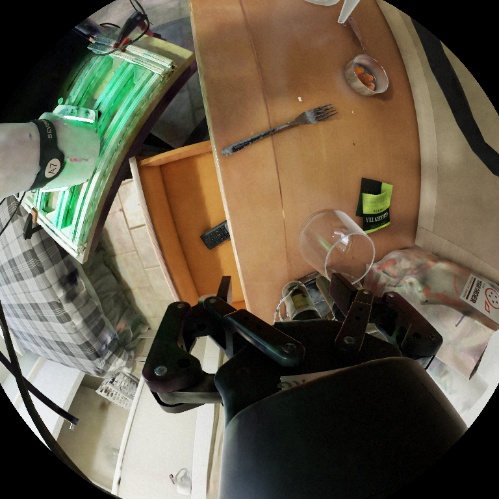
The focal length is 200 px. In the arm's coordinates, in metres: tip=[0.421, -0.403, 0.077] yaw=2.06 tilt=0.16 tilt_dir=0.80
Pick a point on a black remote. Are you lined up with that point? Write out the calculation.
Black remote: pixel (217, 237)
Going straight down, the gripper lands at: (262, 229)
Error right in the picture ≈ -0.095 m
Error up in the picture ≈ -0.091 m
Picture right, in the arm's axes = (cos(yaw), sin(yaw)) = (cos(2.06), sin(2.06)) = (-0.470, 0.883)
Picture up, in the arm's axes = (-sin(yaw), cos(yaw)) = (-0.883, -0.470)
Move = error right × picture right + error up × picture up = -0.095 × (-0.470, 0.883) + (-0.091) × (-0.883, -0.470) = (0.125, -0.041) m
Goal = tip + move = (0.421, -0.403) + (0.125, -0.041) = (0.546, -0.444) m
Length of the move = √(0.125² + (-0.041)²) = 0.132 m
Lined up (within 0.02 m)? 0.132 ≥ 0.02, so no
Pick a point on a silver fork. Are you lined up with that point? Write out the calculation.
Silver fork: pixel (304, 117)
Going straight down, the gripper lands at: (262, 229)
Error right in the picture ≈ 0.062 m
Error up in the picture ≈ 0.173 m
Picture right, in the arm's axes = (cos(yaw), sin(yaw)) = (cos(2.06), sin(2.06)) = (-0.470, 0.883)
Picture up, in the arm's axes = (-sin(yaw), cos(yaw)) = (-0.883, -0.470)
Move = error right × picture right + error up × picture up = 0.062 × (-0.470, 0.883) + 0.173 × (-0.883, -0.470) = (-0.182, -0.027) m
Goal = tip + move = (0.421, -0.403) + (-0.182, -0.027) = (0.239, -0.430) m
Length of the move = √((-0.182)² + (-0.027)²) = 0.184 m
Lined up (within 0.02 m)? 0.184 ≥ 0.02, so no
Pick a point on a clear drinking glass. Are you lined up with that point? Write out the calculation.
Clear drinking glass: pixel (334, 249)
Going straight down, the gripper lands at: (262, 229)
Error right in the picture ≈ 0.119 m
Error up in the picture ≈ -0.029 m
Picture right, in the arm's axes = (cos(yaw), sin(yaw)) = (cos(2.06), sin(2.06)) = (-0.470, 0.883)
Picture up, in the arm's axes = (-sin(yaw), cos(yaw)) = (-0.883, -0.470)
Move = error right × picture right + error up × picture up = 0.119 × (-0.470, 0.883) + (-0.029) × (-0.883, -0.470) = (-0.030, 0.119) m
Goal = tip + move = (0.421, -0.403) + (-0.030, 0.119) = (0.391, -0.284) m
Length of the move = √((-0.030)² + 0.119²) = 0.123 m
Lined up (within 0.02 m)? 0.123 ≥ 0.02, so no
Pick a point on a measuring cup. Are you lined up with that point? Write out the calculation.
Measuring cup: pixel (371, 68)
Going straight down, the gripper lands at: (262, 229)
Error right in the picture ≈ 0.189 m
Error up in the picture ≈ 0.298 m
Picture right, in the arm's axes = (cos(yaw), sin(yaw)) = (cos(2.06), sin(2.06)) = (-0.470, 0.883)
Picture up, in the arm's axes = (-sin(yaw), cos(yaw)) = (-0.883, -0.470)
Move = error right × picture right + error up × picture up = 0.189 × (-0.470, 0.883) + 0.298 × (-0.883, -0.470) = (-0.352, 0.027) m
Goal = tip + move = (0.421, -0.403) + (-0.352, 0.027) = (0.069, -0.376) m
Length of the move = √((-0.352)² + 0.027²) = 0.353 m
Lined up (within 0.02 m)? 0.353 ≥ 0.02, so no
